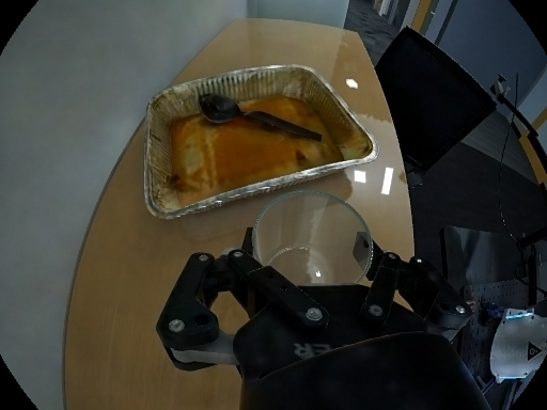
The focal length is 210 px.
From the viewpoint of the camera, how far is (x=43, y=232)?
0.618 ft

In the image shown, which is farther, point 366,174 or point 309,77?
point 309,77

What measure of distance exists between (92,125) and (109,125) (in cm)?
4.5

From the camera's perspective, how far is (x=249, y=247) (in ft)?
0.422

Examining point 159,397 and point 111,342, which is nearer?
point 159,397

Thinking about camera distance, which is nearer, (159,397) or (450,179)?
(159,397)

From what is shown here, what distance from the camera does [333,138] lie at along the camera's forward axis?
353 mm

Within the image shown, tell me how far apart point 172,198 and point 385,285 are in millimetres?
284

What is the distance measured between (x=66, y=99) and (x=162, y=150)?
0.642 feet

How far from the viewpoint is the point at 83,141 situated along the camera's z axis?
25.4cm

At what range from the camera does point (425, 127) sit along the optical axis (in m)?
0.524

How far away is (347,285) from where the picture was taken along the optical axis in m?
0.096

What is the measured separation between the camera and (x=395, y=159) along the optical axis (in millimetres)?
350

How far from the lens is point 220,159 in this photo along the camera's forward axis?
328 millimetres

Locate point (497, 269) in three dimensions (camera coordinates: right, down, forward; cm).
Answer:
(59.3, 17.1, 32.6)

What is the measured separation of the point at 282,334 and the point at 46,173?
37.1 centimetres

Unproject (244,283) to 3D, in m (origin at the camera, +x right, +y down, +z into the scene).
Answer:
(-0.017, 0.045, 0.116)
